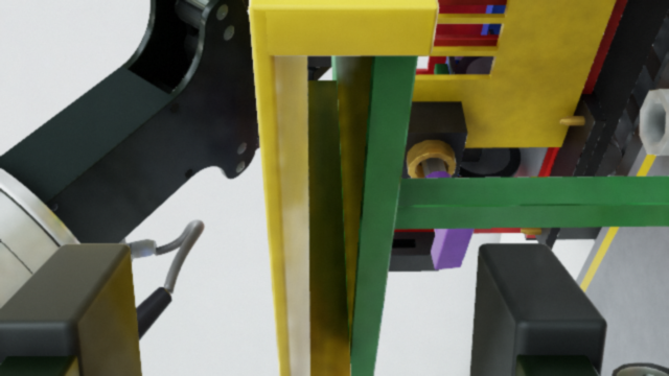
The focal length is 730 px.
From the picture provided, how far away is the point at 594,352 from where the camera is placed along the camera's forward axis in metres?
0.062

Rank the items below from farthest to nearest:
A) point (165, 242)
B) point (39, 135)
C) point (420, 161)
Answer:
point (165, 242)
point (420, 161)
point (39, 135)

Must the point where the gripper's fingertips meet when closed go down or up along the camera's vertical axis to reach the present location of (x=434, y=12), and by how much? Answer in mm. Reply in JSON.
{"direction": "up", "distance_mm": 25}

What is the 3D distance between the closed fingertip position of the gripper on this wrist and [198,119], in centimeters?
18.6

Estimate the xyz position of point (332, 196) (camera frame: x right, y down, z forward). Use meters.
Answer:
(0.000, 0.002, 0.150)

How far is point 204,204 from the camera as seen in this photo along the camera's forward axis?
26.62 inches

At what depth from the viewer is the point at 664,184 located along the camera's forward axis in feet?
0.508

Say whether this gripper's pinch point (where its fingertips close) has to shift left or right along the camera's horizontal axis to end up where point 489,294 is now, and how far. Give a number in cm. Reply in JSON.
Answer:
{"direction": "right", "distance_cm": 1.8}

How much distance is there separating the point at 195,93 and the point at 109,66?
0.384 m

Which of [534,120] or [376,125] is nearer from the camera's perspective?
[376,125]

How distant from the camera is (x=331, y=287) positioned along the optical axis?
135 mm

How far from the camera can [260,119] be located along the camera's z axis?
44mm

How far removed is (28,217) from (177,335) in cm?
59.1

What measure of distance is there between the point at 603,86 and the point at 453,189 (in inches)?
8.96

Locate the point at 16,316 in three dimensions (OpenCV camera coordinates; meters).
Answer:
(-0.027, 0.011, 0.062)

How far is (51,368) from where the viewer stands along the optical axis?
0.060 meters

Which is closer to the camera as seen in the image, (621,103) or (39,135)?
(39,135)

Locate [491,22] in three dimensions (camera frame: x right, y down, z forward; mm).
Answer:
(65, -68, 299)

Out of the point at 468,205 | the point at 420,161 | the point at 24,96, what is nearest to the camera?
the point at 468,205

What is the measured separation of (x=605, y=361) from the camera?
1.140ft

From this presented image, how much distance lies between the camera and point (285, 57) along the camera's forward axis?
0.044 metres

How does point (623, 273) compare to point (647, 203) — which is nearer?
point (647, 203)

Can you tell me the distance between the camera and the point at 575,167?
1.142 feet

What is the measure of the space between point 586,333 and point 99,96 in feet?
0.670

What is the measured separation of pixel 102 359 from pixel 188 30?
0.672 feet

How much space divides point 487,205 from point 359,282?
0.159 ft

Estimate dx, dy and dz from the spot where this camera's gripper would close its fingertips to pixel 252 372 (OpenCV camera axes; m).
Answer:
(-0.088, 0.188, 0.726)
